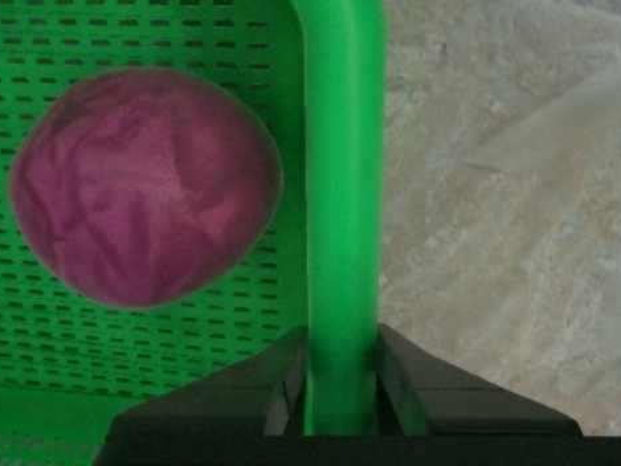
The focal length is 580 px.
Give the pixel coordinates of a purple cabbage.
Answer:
(131, 211)

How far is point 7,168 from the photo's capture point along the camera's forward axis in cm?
24.9

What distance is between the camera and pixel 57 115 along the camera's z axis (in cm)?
16.5

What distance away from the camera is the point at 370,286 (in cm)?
12.2

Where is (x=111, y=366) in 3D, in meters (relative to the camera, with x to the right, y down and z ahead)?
(-0.089, 0.060, 0.266)

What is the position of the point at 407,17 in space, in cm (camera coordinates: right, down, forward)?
(3.3, -7.2, 19.4)

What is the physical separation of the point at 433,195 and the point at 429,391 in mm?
133

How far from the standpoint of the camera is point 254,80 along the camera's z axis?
0.207 metres

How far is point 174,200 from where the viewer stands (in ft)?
0.509

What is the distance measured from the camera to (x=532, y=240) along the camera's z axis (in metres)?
0.210

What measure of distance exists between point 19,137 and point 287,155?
109 mm

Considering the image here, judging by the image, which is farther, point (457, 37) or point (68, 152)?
point (457, 37)

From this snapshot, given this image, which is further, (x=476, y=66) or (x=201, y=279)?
(x=476, y=66)

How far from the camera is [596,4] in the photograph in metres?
0.180

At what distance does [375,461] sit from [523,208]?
0.161m

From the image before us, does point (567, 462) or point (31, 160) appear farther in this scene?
point (31, 160)

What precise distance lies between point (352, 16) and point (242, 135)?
2.91 inches

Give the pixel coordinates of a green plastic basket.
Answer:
[335, 171]

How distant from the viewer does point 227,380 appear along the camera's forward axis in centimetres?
9.5
